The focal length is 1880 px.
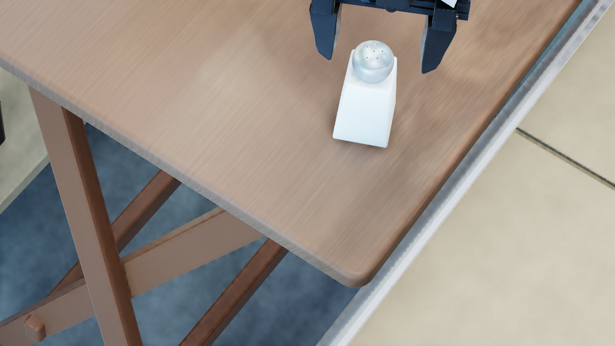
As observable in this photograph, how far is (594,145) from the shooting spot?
118.9 cm

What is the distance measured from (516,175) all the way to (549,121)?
0.05 m

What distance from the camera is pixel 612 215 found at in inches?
45.74

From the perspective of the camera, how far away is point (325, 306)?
1900 mm

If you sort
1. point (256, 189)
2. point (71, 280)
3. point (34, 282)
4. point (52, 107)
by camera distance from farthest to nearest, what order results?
point (34, 282)
point (71, 280)
point (52, 107)
point (256, 189)

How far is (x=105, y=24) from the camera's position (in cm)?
121.8

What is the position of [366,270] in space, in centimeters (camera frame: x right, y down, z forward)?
(3.5, 5.8, 113.2)

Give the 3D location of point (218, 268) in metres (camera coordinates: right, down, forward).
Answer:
(-0.090, 0.097, 1.916)

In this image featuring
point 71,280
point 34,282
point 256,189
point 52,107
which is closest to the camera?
point 256,189

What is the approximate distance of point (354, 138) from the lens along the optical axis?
117.6cm

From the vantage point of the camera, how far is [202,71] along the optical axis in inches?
47.34

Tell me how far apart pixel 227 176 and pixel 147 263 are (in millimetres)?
349

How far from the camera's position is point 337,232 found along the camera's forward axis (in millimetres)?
1145

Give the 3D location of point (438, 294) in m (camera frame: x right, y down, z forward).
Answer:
(0.078, 0.072, 1.125)

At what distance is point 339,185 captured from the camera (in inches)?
45.78

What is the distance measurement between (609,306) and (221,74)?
0.29 m

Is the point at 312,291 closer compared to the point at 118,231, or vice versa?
the point at 118,231

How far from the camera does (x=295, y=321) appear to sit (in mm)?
1889

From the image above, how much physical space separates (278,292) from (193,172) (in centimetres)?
75.4

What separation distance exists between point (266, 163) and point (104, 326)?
1.538 feet

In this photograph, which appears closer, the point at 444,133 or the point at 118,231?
the point at 444,133

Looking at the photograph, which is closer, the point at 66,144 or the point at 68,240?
the point at 66,144

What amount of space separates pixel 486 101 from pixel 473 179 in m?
0.23
